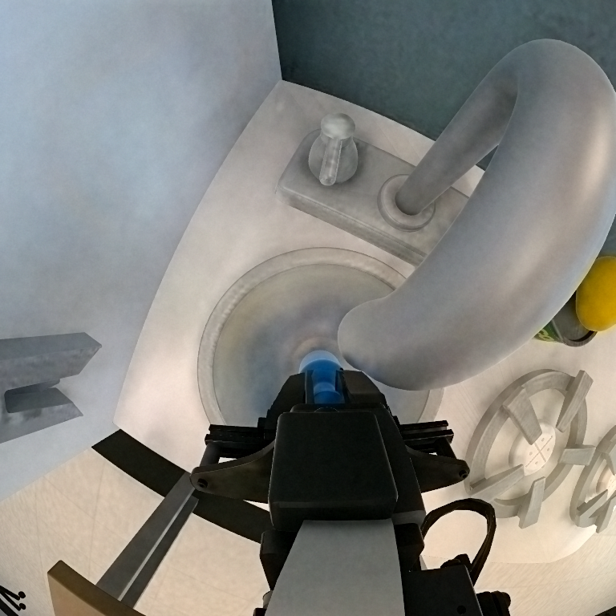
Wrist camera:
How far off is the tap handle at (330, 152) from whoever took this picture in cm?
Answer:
12.5
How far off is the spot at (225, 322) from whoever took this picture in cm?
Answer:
18.5
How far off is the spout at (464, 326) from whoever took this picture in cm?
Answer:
3.3
